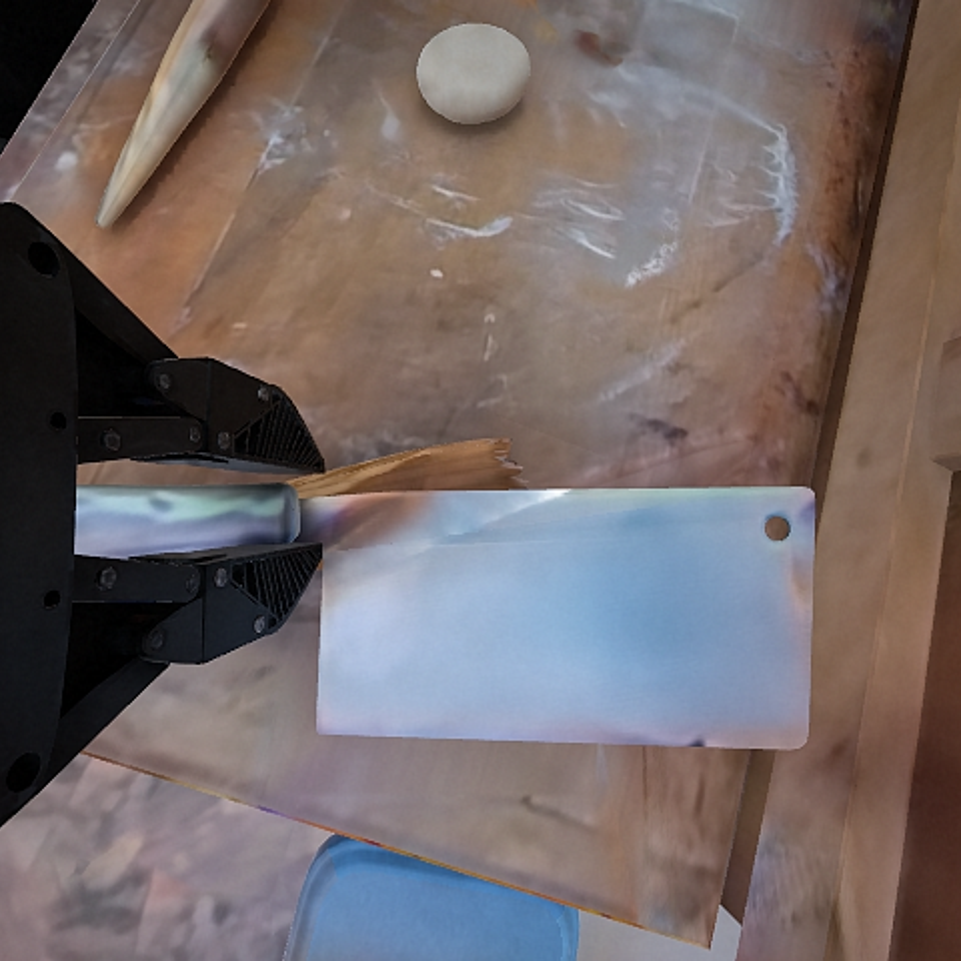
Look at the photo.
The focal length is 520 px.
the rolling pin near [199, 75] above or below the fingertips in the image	above
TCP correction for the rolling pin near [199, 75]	left: 0.10 m, up: 0.26 m
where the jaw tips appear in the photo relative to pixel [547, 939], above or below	above
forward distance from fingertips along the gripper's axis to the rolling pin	0.08 m
